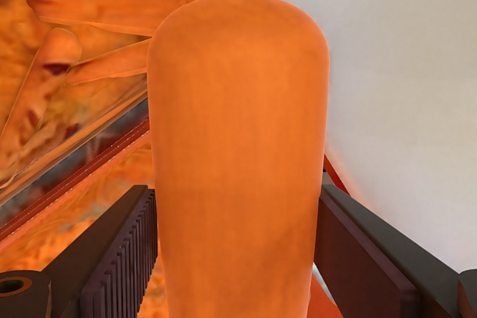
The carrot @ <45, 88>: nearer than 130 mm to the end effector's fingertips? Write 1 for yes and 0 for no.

0

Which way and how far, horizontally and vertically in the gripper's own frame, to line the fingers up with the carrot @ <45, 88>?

left 152 mm, up 37 mm

